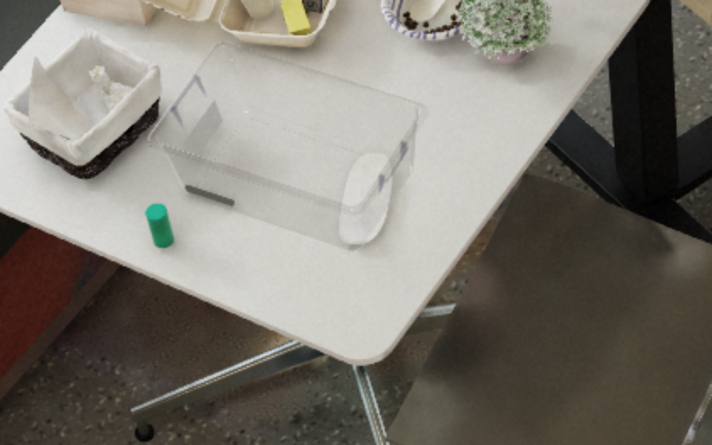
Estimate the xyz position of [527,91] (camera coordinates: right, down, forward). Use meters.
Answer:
(0.234, -0.178, 3.733)

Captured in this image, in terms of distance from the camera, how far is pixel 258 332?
4.456m

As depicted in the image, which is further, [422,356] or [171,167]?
[422,356]

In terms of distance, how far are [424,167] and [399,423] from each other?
1.166 ft

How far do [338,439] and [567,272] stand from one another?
1.958 ft

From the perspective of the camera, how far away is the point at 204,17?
3.837 meters

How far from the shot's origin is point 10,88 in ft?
12.665

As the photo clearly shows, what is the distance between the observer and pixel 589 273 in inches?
152.83

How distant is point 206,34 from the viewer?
12.728 feet

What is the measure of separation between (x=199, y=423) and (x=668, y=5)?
0.997 m

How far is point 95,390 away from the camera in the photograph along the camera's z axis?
4.423 meters

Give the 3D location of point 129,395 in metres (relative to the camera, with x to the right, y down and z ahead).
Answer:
(-0.367, 0.280, 4.407)

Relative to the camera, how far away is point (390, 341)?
3.488m

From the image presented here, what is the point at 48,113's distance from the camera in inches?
145.11

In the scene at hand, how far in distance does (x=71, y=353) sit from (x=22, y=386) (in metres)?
0.099

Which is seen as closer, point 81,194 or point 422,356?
point 81,194
